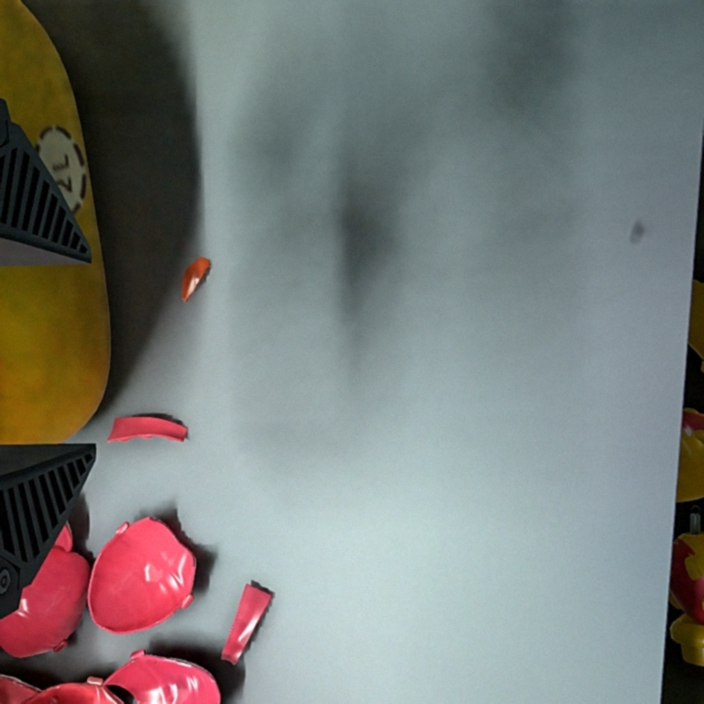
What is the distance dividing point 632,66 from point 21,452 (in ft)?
0.75

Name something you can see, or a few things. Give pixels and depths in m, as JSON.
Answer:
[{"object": "red shell", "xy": [122, 577], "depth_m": 0.300}, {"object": "curved red strip", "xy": [127, 426], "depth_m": 0.301}]

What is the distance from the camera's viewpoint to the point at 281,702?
11.43 inches

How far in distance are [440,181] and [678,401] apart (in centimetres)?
11.3

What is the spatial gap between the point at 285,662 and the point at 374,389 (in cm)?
11.1

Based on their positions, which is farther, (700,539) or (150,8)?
(700,539)

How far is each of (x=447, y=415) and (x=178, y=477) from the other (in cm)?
11.0

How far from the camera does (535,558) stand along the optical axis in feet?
0.88

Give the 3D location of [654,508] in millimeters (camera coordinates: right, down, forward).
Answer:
(103, 53, 259)

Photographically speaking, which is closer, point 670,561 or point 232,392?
point 670,561

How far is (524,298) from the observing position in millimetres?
269

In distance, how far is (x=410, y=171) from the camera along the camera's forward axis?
27.9cm

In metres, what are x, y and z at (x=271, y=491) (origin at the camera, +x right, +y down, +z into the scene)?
(-0.031, 0.054, 0.292)

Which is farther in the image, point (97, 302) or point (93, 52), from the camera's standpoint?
point (93, 52)

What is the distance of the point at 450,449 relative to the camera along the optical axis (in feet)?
0.90

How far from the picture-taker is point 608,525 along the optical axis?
262 millimetres

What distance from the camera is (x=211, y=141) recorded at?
11.74 inches

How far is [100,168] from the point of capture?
12.19 inches
